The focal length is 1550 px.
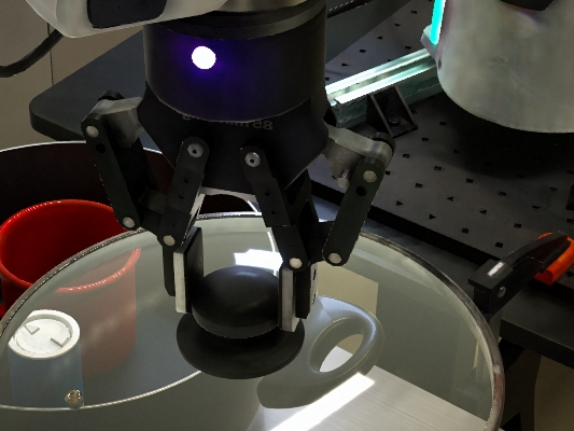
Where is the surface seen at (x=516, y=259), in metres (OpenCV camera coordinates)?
(0.139, 0.026, 0.940)

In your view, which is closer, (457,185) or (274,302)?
(274,302)

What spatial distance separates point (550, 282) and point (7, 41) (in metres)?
1.20

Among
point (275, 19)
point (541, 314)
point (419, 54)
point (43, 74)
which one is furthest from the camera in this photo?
point (43, 74)

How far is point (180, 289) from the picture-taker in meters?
0.71

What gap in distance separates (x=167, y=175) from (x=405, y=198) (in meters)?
0.17

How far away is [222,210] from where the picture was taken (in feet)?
3.19

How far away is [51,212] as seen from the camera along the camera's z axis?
3.195 ft

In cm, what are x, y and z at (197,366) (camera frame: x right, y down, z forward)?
(-4.1, 6.9, 70.7)

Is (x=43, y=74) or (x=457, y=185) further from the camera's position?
(x=43, y=74)

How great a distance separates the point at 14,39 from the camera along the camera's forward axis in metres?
2.02

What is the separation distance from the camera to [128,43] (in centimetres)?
121.9

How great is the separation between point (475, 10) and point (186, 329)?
401 mm

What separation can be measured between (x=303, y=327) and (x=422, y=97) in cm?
44.4

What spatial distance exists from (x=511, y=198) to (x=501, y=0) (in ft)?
0.44

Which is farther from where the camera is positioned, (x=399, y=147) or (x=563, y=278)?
(x=399, y=147)

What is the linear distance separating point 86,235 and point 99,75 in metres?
0.23

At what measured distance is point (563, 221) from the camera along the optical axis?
1.02 meters

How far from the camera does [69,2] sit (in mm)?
552

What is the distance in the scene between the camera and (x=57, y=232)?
38.74 inches

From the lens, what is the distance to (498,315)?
0.95 metres

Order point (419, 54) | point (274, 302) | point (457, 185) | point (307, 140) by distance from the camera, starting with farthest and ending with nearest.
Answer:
1. point (419, 54)
2. point (457, 185)
3. point (274, 302)
4. point (307, 140)

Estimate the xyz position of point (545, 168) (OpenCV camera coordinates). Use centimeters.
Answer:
(17.9, -3.2, 107.2)
